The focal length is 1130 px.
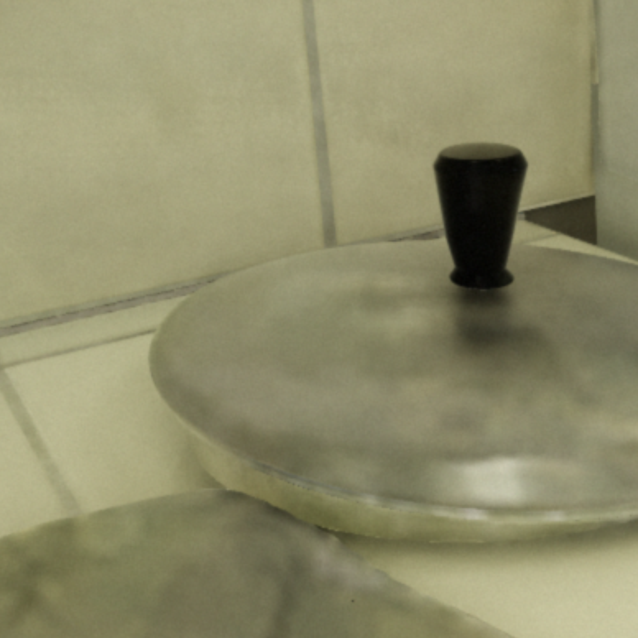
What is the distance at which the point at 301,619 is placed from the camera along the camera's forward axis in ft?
0.596

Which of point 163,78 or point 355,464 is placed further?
point 163,78

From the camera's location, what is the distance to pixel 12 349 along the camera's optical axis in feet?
1.065

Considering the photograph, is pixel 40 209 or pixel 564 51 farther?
pixel 564 51

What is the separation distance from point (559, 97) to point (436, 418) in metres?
0.213

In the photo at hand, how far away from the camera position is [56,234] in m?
0.334

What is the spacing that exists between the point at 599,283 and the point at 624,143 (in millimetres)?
82

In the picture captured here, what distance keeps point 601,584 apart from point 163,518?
7.8 cm

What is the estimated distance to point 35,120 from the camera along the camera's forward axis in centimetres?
32.2

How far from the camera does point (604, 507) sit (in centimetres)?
19.7

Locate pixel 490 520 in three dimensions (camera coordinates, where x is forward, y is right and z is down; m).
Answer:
(0.197, 0.030, 0.035)

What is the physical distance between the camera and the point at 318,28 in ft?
1.147

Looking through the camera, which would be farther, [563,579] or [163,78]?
[163,78]

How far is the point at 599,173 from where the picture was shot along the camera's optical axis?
0.364 m

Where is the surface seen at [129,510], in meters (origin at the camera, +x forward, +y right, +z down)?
(0.214, -0.035, 0.036)

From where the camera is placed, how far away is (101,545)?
0.203 meters

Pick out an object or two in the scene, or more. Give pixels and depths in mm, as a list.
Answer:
- metal lid (380, 415): 218 mm

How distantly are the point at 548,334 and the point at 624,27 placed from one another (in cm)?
13.0
